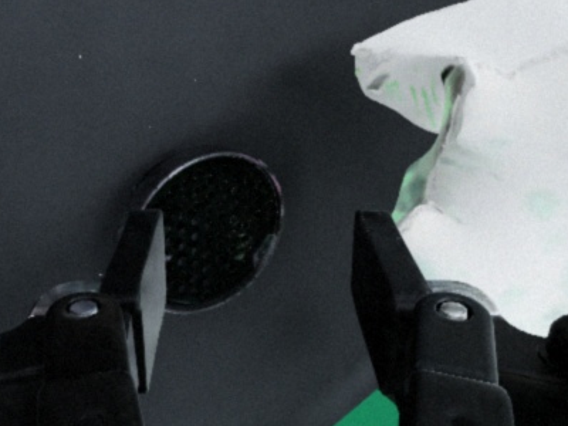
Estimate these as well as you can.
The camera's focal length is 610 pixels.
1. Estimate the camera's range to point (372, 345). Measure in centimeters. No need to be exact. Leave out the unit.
12
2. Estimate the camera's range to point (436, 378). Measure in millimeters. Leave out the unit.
75
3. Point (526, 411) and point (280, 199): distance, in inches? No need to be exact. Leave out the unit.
9
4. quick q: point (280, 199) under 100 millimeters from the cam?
no
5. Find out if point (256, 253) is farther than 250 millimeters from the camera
yes
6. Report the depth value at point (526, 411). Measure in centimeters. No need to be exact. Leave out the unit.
9
